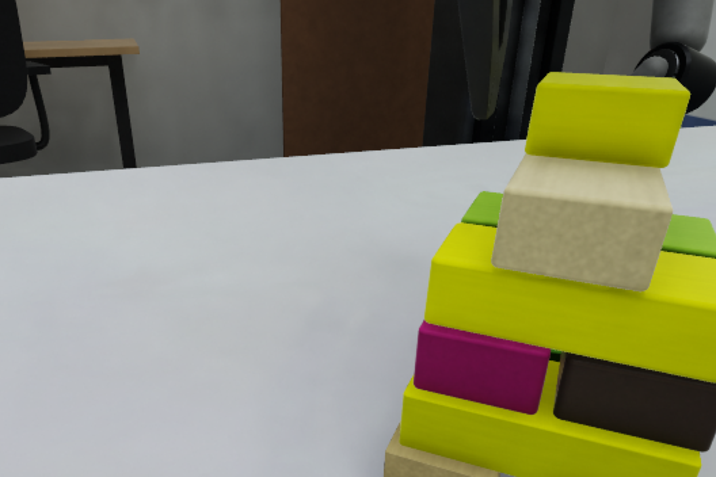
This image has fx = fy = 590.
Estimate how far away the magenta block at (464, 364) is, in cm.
11.8
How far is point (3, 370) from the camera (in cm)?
20.2
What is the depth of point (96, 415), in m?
0.178
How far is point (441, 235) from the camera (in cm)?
31.3
